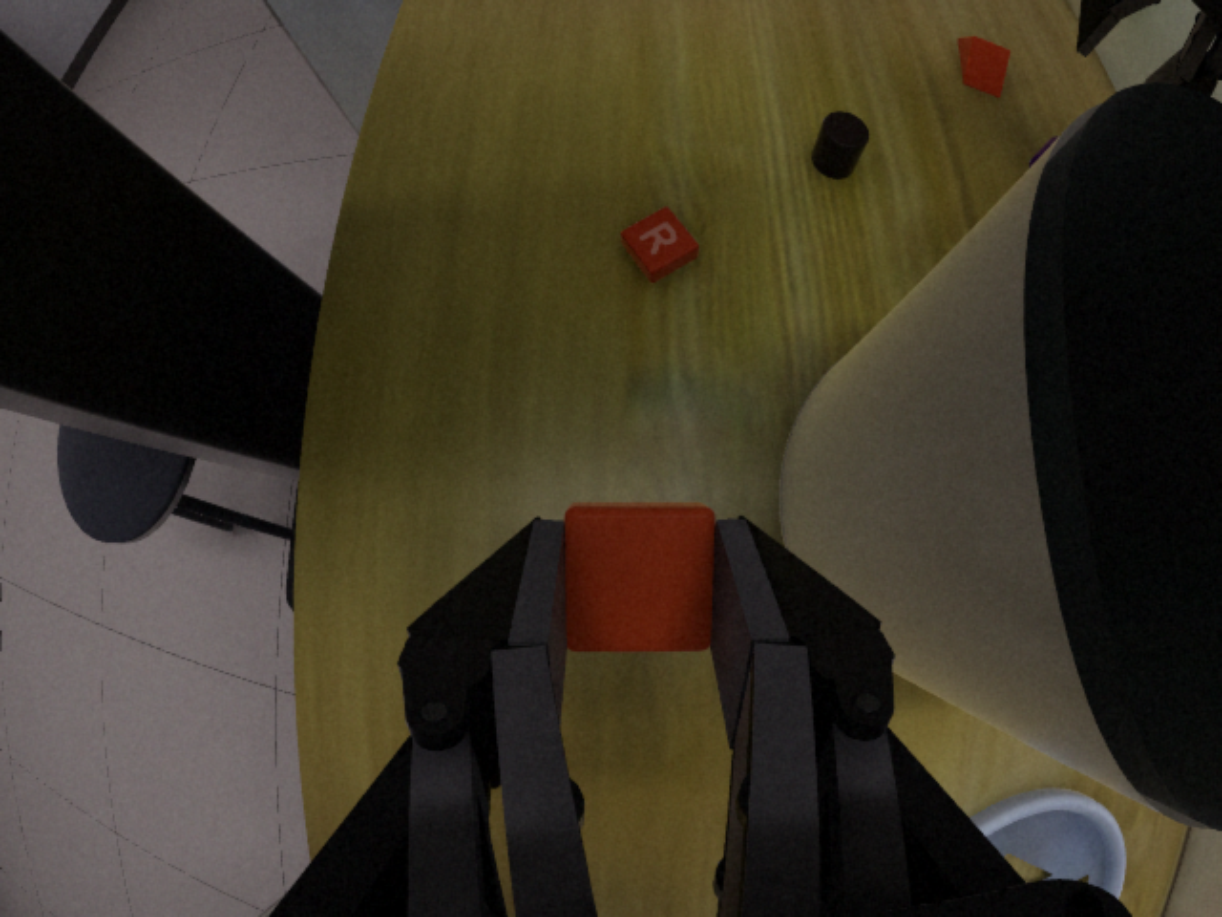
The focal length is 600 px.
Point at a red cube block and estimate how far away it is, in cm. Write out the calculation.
Pixel: (615, 570)
Edges: (639, 502), (639, 651)
Apparent size = 651 - 502 = 149 px
Real size ≈ 3.1 cm
Depth = focal length · real size / apparent size = 600 · 3.1 / 149 = 12.5 cm
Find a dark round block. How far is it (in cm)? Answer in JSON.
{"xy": [841, 157], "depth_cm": 29.0}
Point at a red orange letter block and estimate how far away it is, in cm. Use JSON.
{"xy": [650, 239], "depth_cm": 30.0}
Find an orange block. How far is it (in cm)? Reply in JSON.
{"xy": [990, 77], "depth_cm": 30.9}
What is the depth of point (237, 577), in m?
1.071
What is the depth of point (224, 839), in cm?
98.5
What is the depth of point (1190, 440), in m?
0.180
